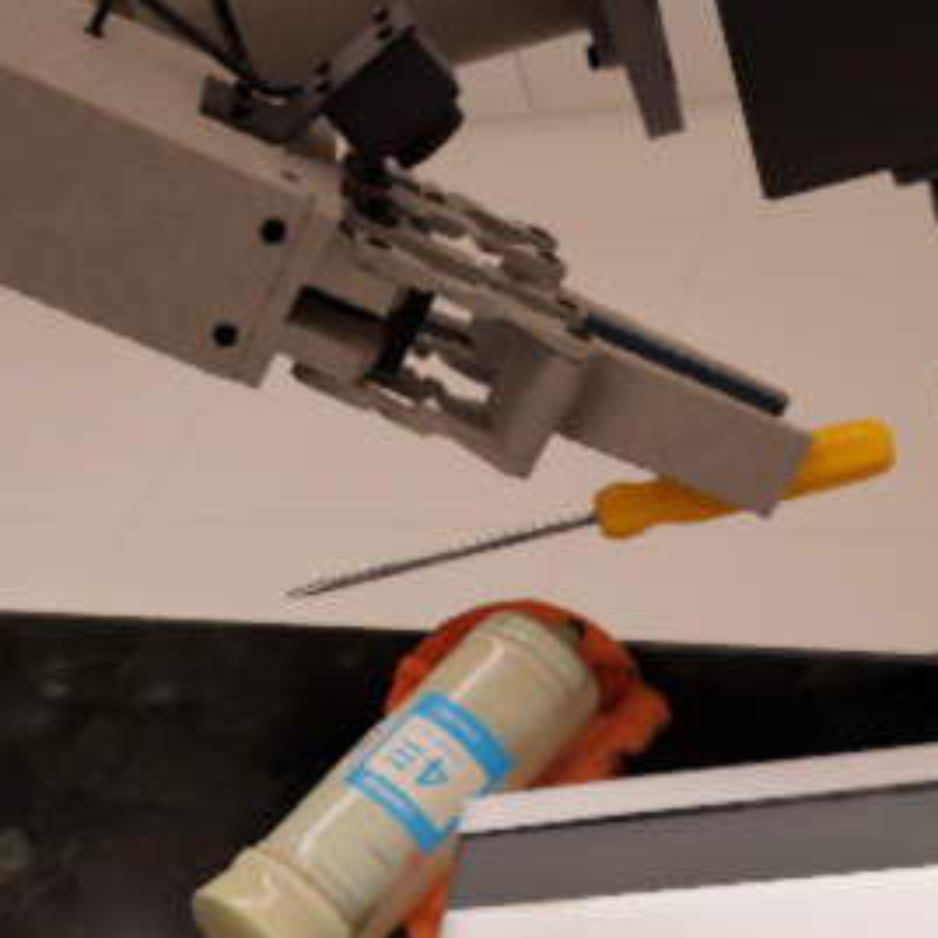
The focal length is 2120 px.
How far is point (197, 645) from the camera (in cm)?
96.2
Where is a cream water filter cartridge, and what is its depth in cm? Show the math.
Position in the image: (400, 810)
Edge pixels: (339, 766), (444, 871)
Size in the image = √((444 − 339)² + (871 − 766)²) = 148 px
Physical size ≈ 5.4 cm
Distance = focal length × physical size ÷ size in the image = 2120 × 5.4 ÷ 148 = 77.4 cm
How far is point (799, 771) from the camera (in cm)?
44.2
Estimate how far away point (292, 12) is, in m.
0.83
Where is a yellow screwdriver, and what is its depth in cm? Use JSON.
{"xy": [628, 505], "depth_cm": 46.7}
